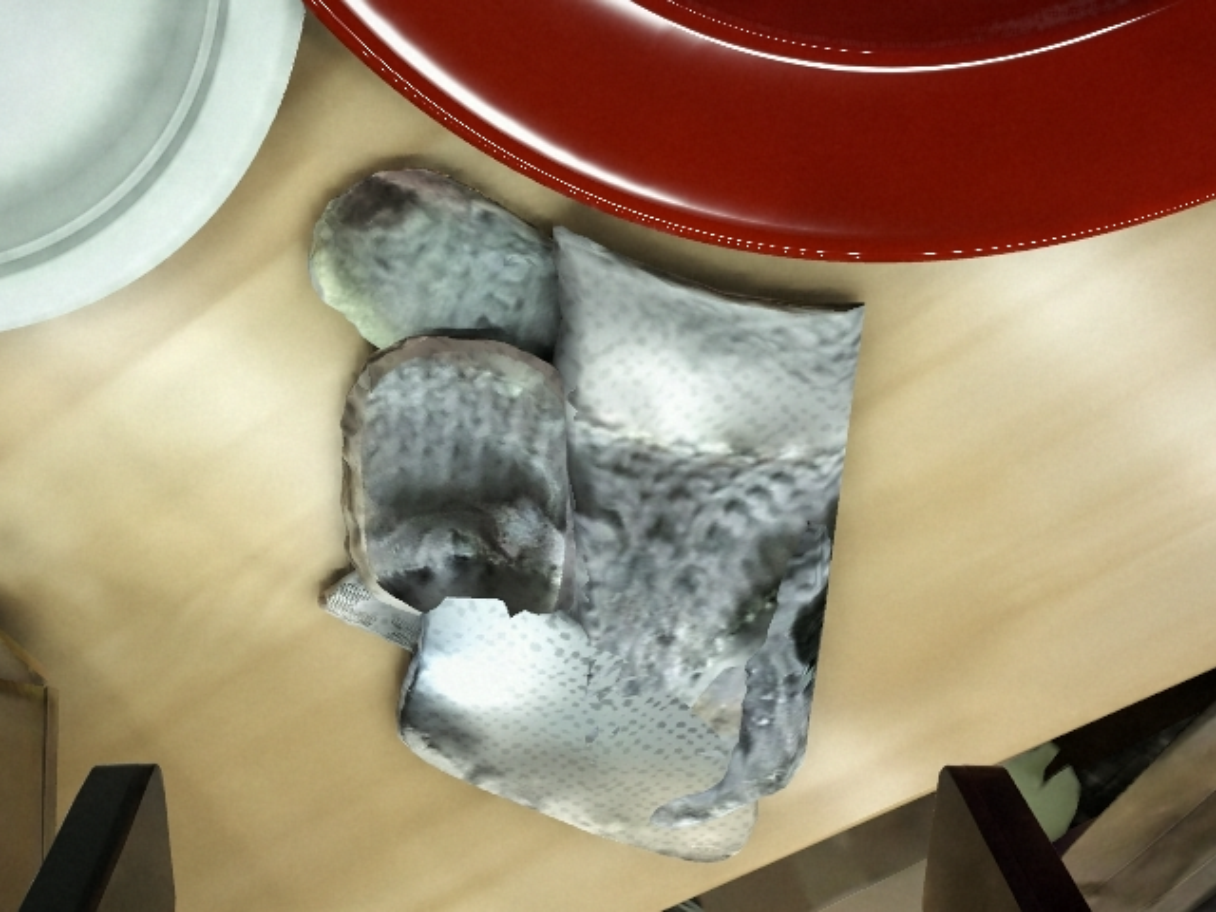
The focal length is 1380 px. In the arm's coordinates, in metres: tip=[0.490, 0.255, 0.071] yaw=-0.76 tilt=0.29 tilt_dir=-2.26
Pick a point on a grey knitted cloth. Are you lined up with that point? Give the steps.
Grey knitted cloth: pixel (684, 426)
Spot straight below the gripper: (516, 241)
Offset right in the picture ≈ 0.035 m
Offset up in the picture ≈ -0.040 m
Picture right, in the arm's axes = (cos(yaw), sin(yaw)) = (cos(-0.76), sin(-0.76)) = (0.725, -0.689)
Picture up, in the arm's axes = (-sin(yaw), cos(yaw)) = (0.689, 0.725)
Move = offset right * picture right + offset up * picture up = 0.035 * (0.725, -0.689) + (-0.040) * (0.689, 0.725) = (-0.002, -0.053) m
Target = tip + move = (0.490, 0.255) + (-0.002, -0.053) = (0.488, 0.202) m
Length of the move = sqrt((-0.002)^2 + (-0.053)^2) = 0.053 m
Lined up (within 0.02 m)? 0.053 >= 0.02, so no
